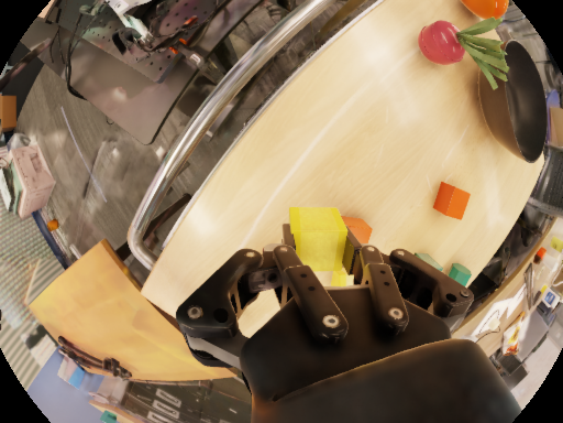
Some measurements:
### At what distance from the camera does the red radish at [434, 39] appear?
Approx. 12.4 centimeters.

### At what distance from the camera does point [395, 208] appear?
Approx. 22.6 centimeters.

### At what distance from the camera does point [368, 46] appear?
Approx. 16.5 centimeters.

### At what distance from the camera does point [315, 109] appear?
Approx. 18.9 centimeters.

